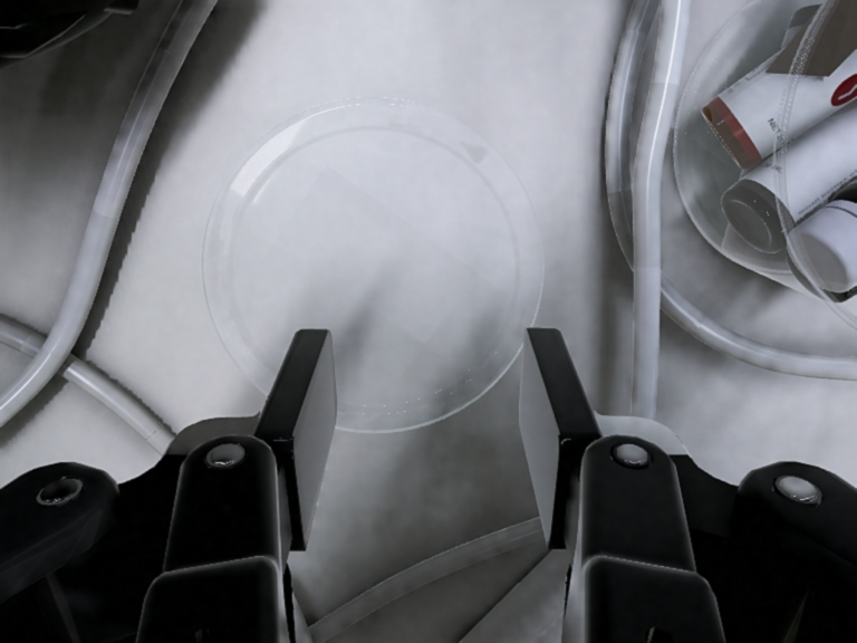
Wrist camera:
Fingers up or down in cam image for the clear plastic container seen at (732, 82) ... Up.
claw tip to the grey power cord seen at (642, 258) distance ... 91 millimetres.
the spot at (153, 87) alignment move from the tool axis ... Left by 81 millimetres, then up by 47 millimetres.
